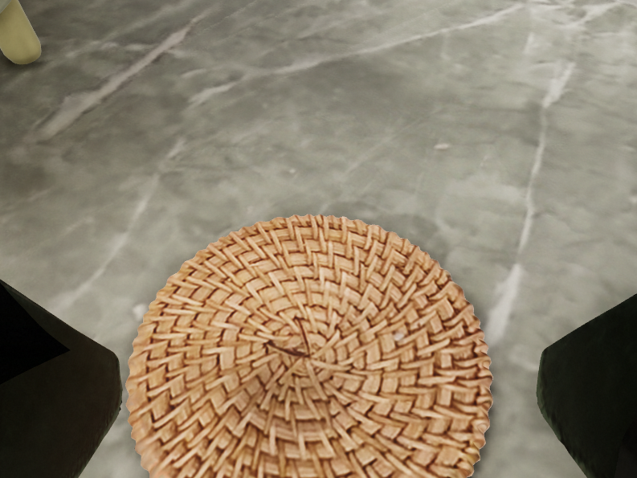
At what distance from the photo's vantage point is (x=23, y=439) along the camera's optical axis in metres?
0.076

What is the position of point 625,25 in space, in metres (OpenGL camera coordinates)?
(0.141, 0.098, -0.241)

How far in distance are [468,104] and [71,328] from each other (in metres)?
0.175

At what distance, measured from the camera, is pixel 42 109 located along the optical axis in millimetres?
219

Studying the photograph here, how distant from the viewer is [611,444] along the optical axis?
8.1cm

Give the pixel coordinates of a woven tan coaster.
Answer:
(266, 381)

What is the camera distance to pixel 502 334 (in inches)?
6.18

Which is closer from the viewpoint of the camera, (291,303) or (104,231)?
(291,303)

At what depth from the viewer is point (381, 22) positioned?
247mm

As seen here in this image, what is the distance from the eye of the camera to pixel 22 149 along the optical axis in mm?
206

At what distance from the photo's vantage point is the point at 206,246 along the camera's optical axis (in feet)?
0.584

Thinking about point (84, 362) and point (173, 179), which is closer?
point (84, 362)

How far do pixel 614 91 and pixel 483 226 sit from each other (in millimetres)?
93

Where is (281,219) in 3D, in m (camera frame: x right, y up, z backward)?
(-0.012, 0.006, -0.175)

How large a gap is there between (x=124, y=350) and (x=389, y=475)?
0.274 feet

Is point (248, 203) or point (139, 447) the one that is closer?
point (139, 447)

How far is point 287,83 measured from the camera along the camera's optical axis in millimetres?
224

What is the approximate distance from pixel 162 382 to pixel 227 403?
0.063 ft
